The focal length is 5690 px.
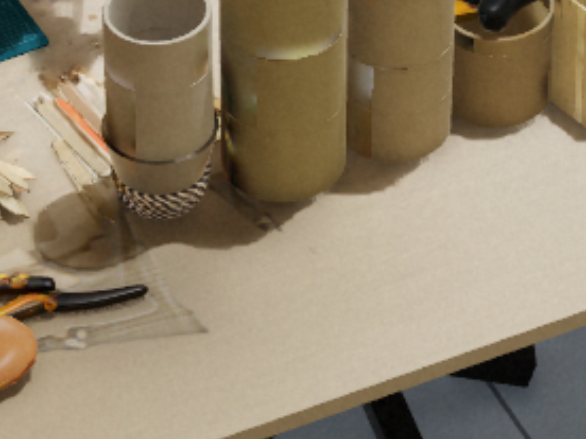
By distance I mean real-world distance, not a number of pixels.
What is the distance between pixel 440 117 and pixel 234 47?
0.646 ft

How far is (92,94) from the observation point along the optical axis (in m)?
4.381

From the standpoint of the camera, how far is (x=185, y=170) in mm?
4241

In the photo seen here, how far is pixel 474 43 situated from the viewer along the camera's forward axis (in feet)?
14.118

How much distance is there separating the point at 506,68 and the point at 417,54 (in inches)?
3.57

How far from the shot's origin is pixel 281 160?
4.268 metres

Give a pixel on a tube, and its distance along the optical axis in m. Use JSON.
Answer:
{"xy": [274, 141], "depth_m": 4.254}

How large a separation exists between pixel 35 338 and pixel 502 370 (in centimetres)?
106.7

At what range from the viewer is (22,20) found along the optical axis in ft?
14.613

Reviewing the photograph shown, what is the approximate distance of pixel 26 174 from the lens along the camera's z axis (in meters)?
4.323

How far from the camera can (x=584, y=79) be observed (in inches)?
170.34

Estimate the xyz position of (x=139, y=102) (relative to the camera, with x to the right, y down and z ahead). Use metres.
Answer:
(-0.113, -0.086, 4.192)

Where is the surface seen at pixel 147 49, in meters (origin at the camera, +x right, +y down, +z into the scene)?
(-0.106, -0.124, 4.154)

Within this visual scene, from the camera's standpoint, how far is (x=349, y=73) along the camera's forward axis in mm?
4292

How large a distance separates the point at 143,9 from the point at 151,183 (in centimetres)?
13.1
